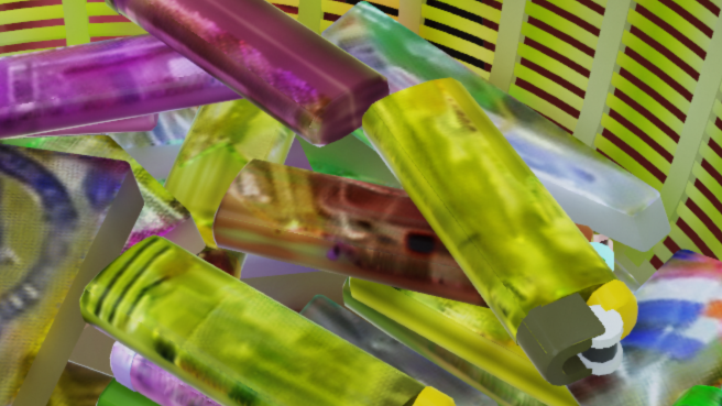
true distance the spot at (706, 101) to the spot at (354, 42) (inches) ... 3.1
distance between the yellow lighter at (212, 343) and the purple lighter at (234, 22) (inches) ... 3.7
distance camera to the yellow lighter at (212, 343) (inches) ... 14.0
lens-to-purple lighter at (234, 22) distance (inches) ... 16.8
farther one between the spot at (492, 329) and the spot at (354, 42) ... spot at (354, 42)
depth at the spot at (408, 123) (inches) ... 15.5
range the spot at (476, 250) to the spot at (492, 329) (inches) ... 0.8
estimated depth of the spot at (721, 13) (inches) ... 15.6
